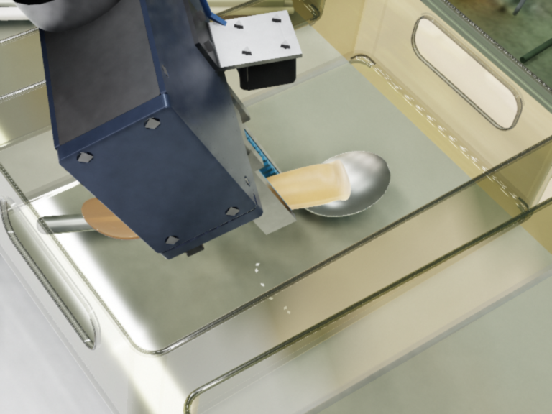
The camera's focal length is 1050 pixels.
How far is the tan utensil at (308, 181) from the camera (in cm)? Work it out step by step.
True span: about 2.0 cm
Endpoints: (305, 166), (313, 206)
Span in the image = sqrt((313 - 305)^2 + (206 - 166)^2) = 41 px
Distance from the camera = focal length * true span / span in the image = 1050 * 2.0 / 41 = 51.2 cm
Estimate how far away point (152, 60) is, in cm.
34.8
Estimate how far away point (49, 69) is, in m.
0.368
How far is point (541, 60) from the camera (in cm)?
163.7
